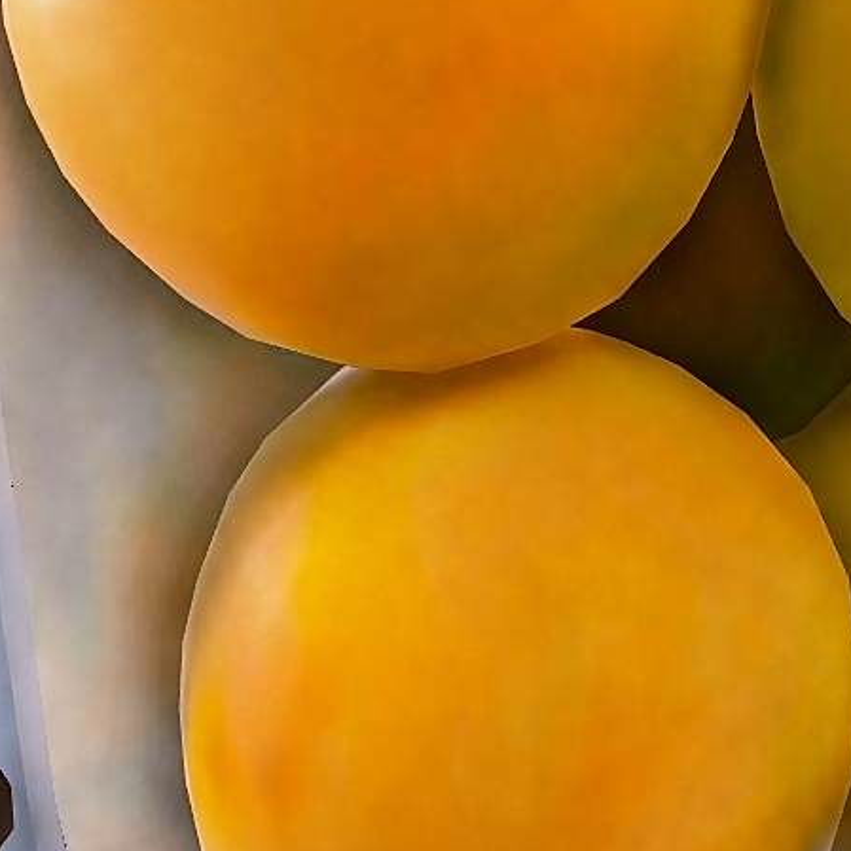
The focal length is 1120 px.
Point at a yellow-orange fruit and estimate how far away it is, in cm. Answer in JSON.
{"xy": [400, 108], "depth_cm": 6.7}
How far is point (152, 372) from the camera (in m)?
0.111
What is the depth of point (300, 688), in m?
0.085
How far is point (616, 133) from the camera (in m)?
0.071
